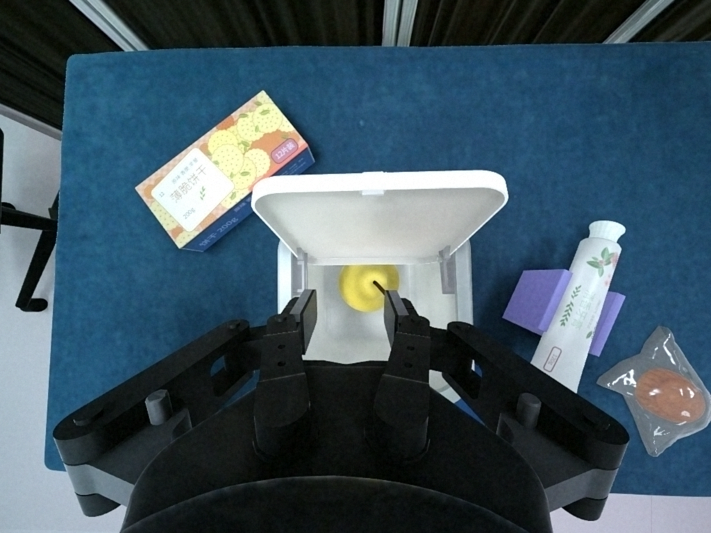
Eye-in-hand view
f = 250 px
What depth does the camera see the white tube at <584, 299> at in meters? Number only.
0.270
How far apart, point to point, are the brown snack at <658, 389> and the white tube at <584, 299> in meters? Number only.
0.181
Estimate the distance between the camera and the brown snack at <658, 389>. In meters, please. Number only.
0.313
What depth does the camera see the purple holder at <541, 285> at in meters? Number only.
0.299
From the camera, how far is the point at <348, 161> in meters? Number only.
0.360
How far into the scene is the point at <265, 187>, counting from the camera in meters? Number only.
0.105
